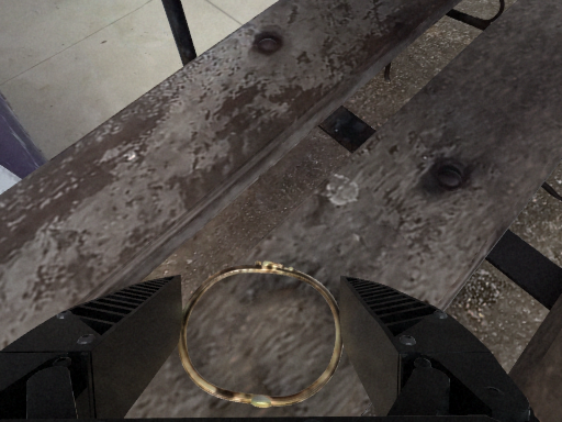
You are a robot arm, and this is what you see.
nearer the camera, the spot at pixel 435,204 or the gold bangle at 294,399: The gold bangle at 294,399
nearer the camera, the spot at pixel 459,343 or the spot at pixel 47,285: The spot at pixel 459,343
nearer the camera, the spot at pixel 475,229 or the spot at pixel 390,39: The spot at pixel 475,229
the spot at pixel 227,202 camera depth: 9 in
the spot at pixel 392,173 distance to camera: 8 in
